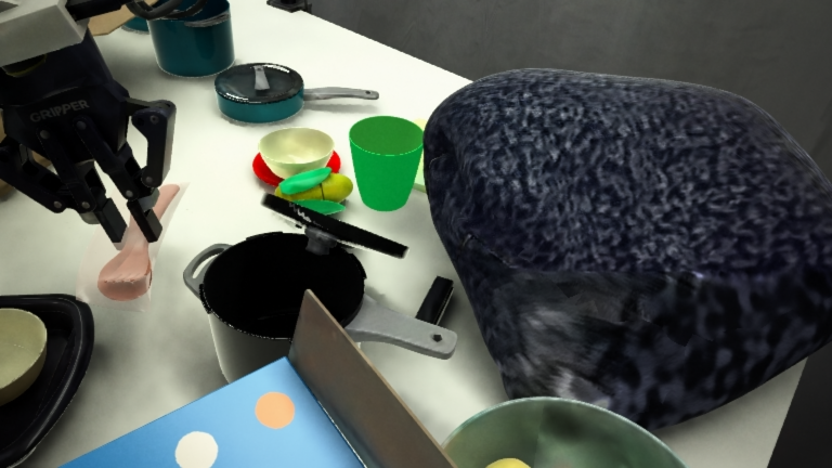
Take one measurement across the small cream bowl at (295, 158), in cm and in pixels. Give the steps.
Real span ≈ 8.2 cm
Edge pixels: (263, 159), (332, 139)
Span in pixels = √((332 - 263)² + (159 - 139)²) = 72 px
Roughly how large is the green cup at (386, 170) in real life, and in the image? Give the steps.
Real span ≈ 10.1 cm
Edge pixels: (386, 116), (386, 211)
Span in pixels = 211 - 116 = 95 px
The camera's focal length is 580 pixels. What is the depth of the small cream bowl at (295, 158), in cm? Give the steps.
Depth = focal length · real span / span in pixels = 580 · 8.2 / 72 = 66.1 cm
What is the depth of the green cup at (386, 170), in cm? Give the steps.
Depth = focal length · real span / span in pixels = 580 · 10.1 / 95 = 61.7 cm
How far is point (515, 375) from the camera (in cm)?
42.0
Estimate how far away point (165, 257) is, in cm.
54.7
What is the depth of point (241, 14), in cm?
101.4
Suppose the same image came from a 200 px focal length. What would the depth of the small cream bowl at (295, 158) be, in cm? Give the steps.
Depth = focal length · real span / span in pixels = 200 · 8.2 / 72 = 22.8 cm
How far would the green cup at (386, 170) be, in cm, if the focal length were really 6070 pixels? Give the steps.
Depth = focal length · real span / span in pixels = 6070 · 10.1 / 95 = 645.3 cm
